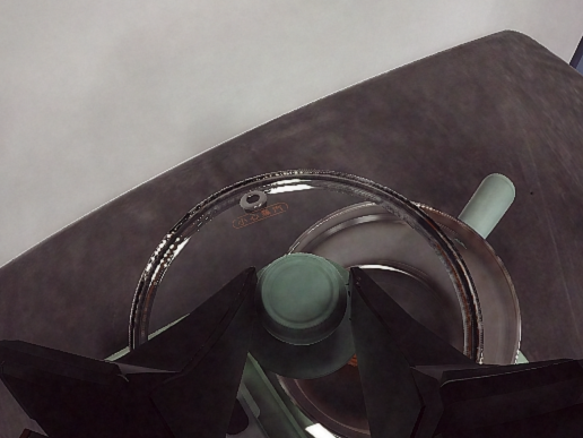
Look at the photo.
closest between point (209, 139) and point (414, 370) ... Point (414, 370).
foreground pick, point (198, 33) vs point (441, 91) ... Point (198, 33).
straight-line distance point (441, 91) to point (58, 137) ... 52cm.
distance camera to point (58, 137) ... 33cm.
